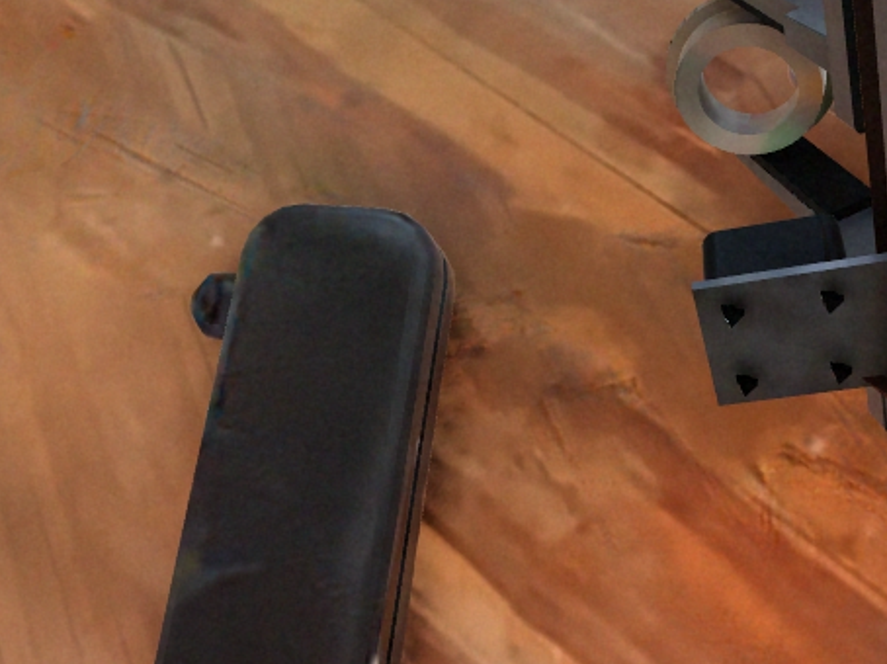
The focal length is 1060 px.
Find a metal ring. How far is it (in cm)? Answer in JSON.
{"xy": [688, 41], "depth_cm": 24.6}
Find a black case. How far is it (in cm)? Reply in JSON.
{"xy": [280, 608], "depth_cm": 36.9}
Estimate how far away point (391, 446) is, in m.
0.383
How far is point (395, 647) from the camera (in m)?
0.390
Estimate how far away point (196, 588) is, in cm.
37.6
